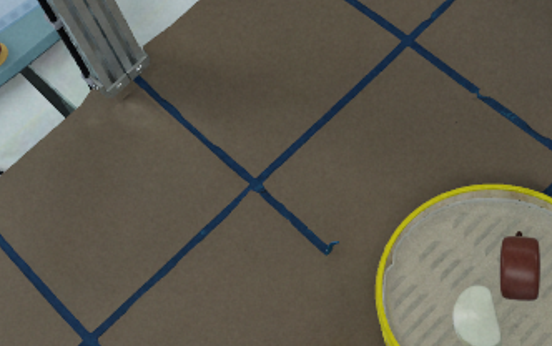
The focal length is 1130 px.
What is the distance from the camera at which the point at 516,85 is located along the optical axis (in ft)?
4.07

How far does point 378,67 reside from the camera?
4.209ft

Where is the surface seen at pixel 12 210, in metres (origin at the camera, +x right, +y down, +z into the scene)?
(-0.305, 0.043, 1.287)

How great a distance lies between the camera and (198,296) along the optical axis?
1.20m

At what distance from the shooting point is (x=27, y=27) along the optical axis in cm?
146.3

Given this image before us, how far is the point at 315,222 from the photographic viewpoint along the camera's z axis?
121.0cm

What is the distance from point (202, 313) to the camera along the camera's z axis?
118.6cm

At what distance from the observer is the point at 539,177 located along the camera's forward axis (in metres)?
1.19

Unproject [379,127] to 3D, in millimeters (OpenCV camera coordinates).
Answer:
(114, -50, 1248)

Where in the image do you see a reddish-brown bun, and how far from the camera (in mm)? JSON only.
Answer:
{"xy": [526, 250], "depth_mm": 1081}

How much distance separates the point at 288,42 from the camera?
4.336 ft

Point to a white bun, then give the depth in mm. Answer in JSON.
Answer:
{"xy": [484, 340], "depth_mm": 1055}
